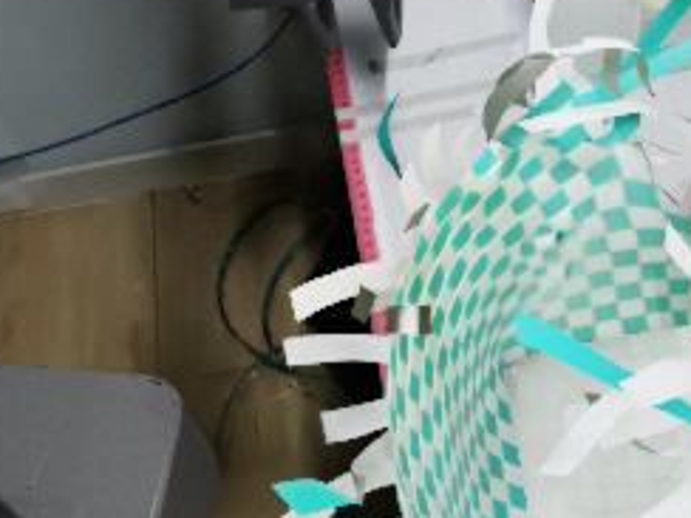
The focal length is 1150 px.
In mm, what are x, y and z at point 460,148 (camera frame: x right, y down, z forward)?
(53, -52, 547)

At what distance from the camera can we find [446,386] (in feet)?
1.894

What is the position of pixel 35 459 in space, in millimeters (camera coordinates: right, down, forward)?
(-345, 224, 1274)

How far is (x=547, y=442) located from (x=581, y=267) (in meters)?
0.101

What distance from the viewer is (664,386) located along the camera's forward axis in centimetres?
44.2

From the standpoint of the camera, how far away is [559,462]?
0.448 metres

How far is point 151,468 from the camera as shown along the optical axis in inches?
49.31

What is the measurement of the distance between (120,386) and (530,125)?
91.0 cm

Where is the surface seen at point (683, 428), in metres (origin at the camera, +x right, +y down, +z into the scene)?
(0.183, 0.092, 0.658)

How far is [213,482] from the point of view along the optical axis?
4.651ft

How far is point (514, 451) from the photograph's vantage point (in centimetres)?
65.9

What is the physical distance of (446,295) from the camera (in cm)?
57.4

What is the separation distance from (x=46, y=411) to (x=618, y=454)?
81.1cm

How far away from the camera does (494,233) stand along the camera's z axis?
599 millimetres

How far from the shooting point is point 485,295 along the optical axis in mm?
615
